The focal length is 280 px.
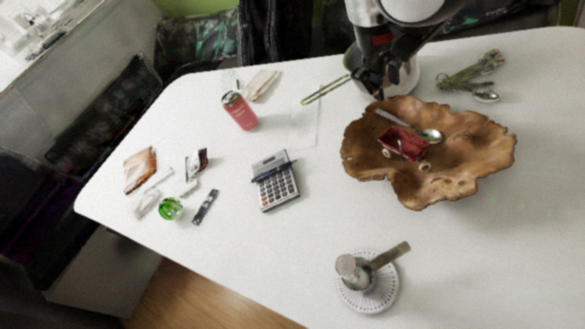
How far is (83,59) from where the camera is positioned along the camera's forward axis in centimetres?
172.3

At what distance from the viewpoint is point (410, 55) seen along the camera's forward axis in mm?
376

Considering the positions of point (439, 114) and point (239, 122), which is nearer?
point (439, 114)

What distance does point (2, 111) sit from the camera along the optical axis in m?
1.482

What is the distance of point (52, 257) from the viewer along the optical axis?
137.8 centimetres

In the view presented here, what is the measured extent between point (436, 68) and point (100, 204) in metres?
1.183

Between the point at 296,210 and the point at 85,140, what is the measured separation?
1564mm

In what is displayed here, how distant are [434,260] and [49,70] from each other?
6.845ft

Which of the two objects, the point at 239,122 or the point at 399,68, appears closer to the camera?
the point at 399,68

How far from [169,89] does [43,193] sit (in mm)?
799

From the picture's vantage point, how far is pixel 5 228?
1.313 meters

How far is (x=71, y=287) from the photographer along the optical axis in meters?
1.387

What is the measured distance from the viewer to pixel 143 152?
1.101m

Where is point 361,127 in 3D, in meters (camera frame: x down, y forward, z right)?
(-0.085, 0.650, 0.158)

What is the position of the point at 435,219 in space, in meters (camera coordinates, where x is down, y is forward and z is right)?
(0.097, 0.497, 0.250)

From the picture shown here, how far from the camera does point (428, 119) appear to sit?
595 mm

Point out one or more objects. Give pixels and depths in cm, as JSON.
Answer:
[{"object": "red can", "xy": [234, 102], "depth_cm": 81.4}, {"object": "brown-orange angular slab", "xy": [138, 164], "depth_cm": 105.4}, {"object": "cushion", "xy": [222, 38], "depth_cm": 169.3}, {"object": "silver measuring spoons", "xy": [455, 82], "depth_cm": 64.4}, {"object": "flat white angular slab", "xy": [135, 204], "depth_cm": 92.2}, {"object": "spoon", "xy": [425, 133], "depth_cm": 59.0}]
